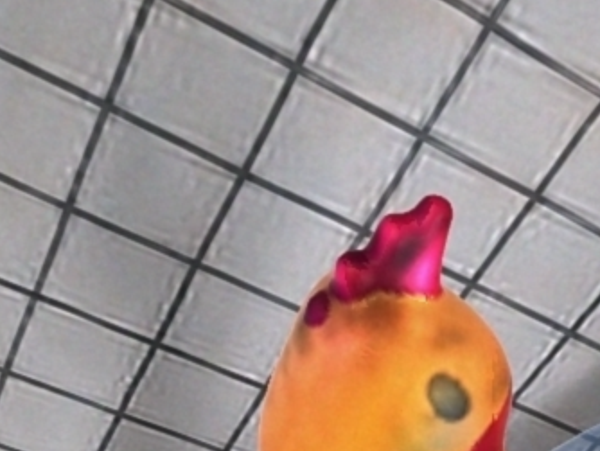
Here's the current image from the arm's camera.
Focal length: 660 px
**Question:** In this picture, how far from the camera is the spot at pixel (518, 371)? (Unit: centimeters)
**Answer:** 26.2 cm or so.

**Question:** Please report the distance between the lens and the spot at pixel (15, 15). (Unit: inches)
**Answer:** Estimated at 8.0 in.

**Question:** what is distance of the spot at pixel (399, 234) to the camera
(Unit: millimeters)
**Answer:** Estimated at 98 mm.

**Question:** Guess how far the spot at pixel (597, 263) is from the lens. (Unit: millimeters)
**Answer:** Roughly 244 mm.

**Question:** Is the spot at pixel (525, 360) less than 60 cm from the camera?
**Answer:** Yes

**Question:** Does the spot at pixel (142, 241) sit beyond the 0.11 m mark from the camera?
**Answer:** Yes

